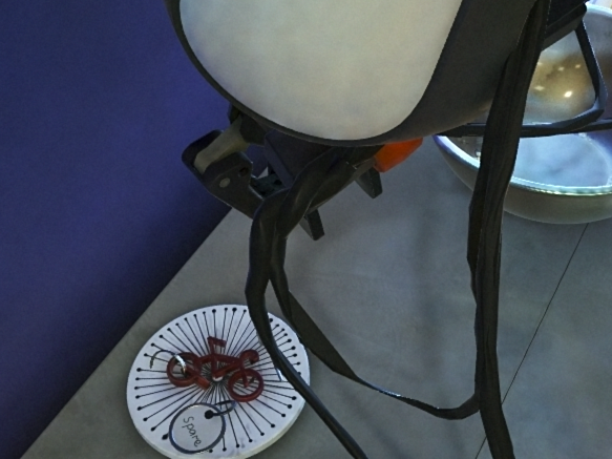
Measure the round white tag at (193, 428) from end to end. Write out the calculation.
Real span ~ 3.1 cm
Opposite edges: (169, 430), (226, 426)
Span in the image = sqrt((226 - 169)**2 + (430 - 426)**2) = 57 px
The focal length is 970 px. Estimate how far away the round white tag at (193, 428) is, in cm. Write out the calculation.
Distance = focal length * real span / span in the image = 970 * 3.1 / 57 = 52.8 cm
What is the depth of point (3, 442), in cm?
53.8
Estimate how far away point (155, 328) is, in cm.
59.0
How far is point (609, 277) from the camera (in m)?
0.62
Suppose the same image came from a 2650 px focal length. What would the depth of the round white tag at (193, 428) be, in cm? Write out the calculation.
Distance = focal length * real span / span in the image = 2650 * 3.1 / 57 = 144.1 cm
